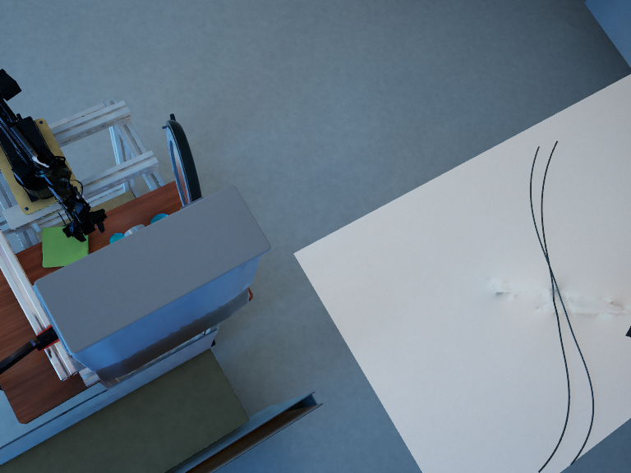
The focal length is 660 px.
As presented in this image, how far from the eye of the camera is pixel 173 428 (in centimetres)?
166.7

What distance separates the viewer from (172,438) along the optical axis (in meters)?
1.659

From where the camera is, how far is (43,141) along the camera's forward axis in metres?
1.556

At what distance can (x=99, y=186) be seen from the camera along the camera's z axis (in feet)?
5.301

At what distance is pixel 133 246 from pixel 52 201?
0.539m

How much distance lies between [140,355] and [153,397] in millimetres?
271

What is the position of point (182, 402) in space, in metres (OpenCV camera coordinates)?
(-0.341, 0.428, 1.689)

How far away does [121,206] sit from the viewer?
165.1 cm

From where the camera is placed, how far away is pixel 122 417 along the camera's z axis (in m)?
1.650

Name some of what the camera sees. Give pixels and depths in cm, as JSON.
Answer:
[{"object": "washing machine door", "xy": [180, 140], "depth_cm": 136.8}]

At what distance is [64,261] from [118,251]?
0.519 metres

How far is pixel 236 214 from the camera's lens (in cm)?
119.4

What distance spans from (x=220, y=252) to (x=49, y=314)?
11.79 inches

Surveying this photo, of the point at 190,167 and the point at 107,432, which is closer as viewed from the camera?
the point at 190,167

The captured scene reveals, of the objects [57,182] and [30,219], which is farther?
[30,219]

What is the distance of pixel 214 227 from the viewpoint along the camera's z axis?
3.868ft

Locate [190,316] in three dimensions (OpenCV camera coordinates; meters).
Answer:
(-0.259, 0.166, 1.360)

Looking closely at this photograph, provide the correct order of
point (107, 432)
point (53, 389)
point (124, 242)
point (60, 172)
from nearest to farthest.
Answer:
point (124, 242) < point (60, 172) < point (53, 389) < point (107, 432)
